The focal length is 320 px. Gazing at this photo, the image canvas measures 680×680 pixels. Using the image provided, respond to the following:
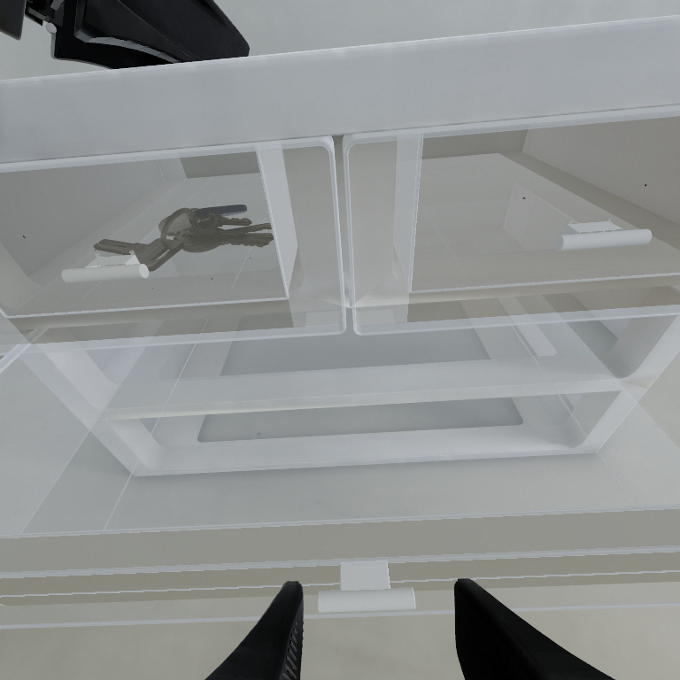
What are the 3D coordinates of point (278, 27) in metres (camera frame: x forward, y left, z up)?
(0.376, 0.071, 0.363)

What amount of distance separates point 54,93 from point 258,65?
5.4 centimetres

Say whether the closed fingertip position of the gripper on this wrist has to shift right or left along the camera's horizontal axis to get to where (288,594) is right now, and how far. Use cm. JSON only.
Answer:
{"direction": "left", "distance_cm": 2.6}

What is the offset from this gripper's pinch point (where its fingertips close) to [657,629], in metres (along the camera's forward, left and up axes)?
(0.067, -0.151, -0.066)

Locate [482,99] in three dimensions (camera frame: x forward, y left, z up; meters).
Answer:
(0.086, -0.038, 0.064)

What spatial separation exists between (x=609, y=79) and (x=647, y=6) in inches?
15.26

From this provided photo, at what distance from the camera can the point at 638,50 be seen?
8.0 centimetres

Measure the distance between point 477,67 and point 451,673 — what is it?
0.247 meters

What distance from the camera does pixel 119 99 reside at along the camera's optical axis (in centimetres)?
8.5

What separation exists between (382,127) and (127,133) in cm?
7.1

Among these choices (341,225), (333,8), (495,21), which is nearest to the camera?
(341,225)

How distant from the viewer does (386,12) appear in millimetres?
346

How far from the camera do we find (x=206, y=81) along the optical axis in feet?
0.272

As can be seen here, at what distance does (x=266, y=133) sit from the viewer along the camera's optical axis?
90 mm

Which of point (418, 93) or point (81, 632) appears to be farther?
point (81, 632)

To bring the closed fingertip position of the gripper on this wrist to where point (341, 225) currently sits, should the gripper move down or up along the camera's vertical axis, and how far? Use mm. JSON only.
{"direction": "up", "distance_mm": 127}

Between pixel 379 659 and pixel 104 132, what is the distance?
0.248m

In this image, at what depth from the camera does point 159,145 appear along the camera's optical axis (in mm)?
92

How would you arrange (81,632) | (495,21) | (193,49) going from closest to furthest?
(193,49) < (81,632) < (495,21)

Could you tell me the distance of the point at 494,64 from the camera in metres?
0.082

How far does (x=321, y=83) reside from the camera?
8.4 centimetres

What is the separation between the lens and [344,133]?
0.297 ft

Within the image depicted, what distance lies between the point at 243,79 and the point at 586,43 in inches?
3.35

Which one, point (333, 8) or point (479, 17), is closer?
point (479, 17)

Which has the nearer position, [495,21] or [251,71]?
[251,71]

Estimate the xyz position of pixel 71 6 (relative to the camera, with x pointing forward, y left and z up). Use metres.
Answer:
(0.196, 0.162, 0.201)

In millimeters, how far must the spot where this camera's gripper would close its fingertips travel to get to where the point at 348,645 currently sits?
106
